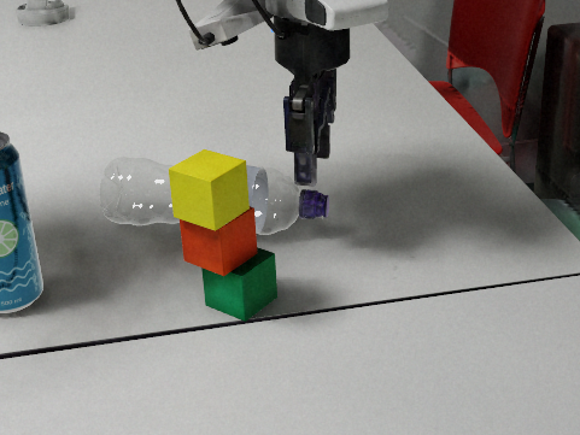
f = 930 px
Could you estimate how far the red chair at (482, 10) is from the camera?

~210.0 centimetres

distance camera the spot at pixel (242, 359)

~81.8 centimetres

Is the white stand at (53, 12) set back farther from the camera than the yellow block at (194, 198)?

yes

Find the depth of the red block at (240, 236).

~84.9 centimetres

What depth does the camera see the green block at (251, 294) at?

~86.4 centimetres

I'm checking: the spot at pixel (449, 222) further than 130 centimetres from the camera?

no

Camera distance of the spot at pixel (187, 104)?

~137.3 centimetres

